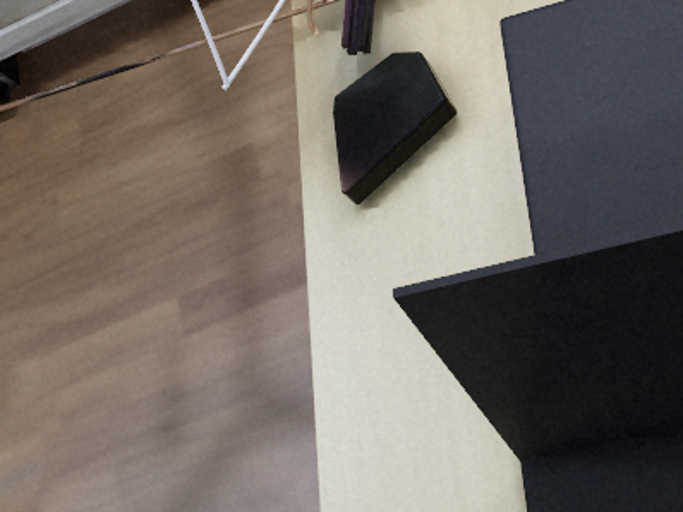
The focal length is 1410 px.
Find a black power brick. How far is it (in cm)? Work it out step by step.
Pixel: (380, 107)
Edges: (338, 159), (433, 70)
Size in pixels = sqrt((433 - 338)^2 + (159 - 70)^2) = 130 px
True size ≈ 10.9 cm
Depth = focal length * true size / size in pixels = 1410 * 10.9 / 130 = 118.2 cm
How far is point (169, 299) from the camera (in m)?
2.107
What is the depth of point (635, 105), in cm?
103.5
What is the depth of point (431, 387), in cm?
109.8
